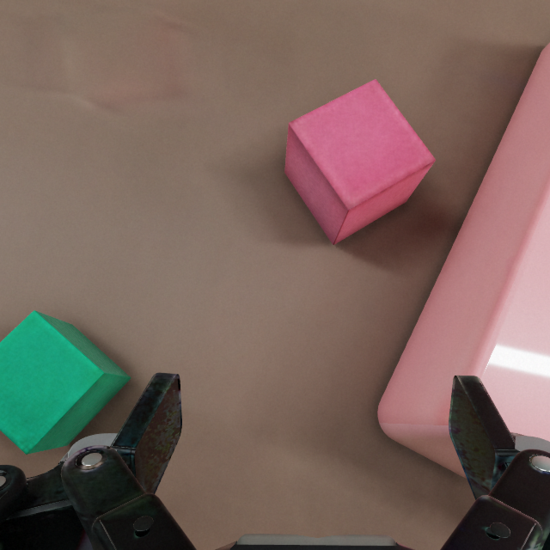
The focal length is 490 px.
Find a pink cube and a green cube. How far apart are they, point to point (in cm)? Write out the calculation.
Pink cube: at (333, 152), depth ≈ 26.9 cm
Green cube: at (18, 376), depth ≈ 23.4 cm
Offset in the image plane ≈ 19.1 cm
Depth offset = 26.9 - 23.4 = 3.5 cm
Distance = √(offset in the image plane² + depth offset²) = √(19.1² + 3.5²) = 19.4 cm
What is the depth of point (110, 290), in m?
0.30
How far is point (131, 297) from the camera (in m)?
0.30
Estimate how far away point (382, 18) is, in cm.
37.0
